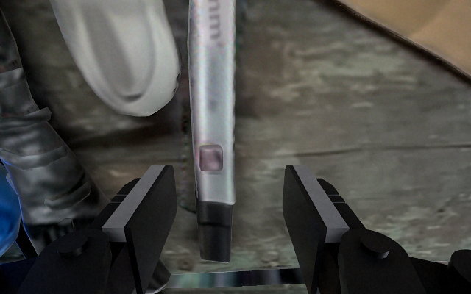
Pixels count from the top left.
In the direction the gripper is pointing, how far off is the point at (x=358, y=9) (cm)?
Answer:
1.8
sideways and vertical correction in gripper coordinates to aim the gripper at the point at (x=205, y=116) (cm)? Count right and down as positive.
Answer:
[-0.8, -2.7]
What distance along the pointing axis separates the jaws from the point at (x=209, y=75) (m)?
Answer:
0.007
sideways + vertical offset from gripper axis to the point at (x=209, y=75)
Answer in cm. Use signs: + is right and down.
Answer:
[-0.6, -4.1]
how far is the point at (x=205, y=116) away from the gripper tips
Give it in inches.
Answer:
1.2
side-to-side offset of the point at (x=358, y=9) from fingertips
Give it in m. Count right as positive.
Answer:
0.044
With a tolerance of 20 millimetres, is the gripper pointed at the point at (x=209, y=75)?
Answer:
no
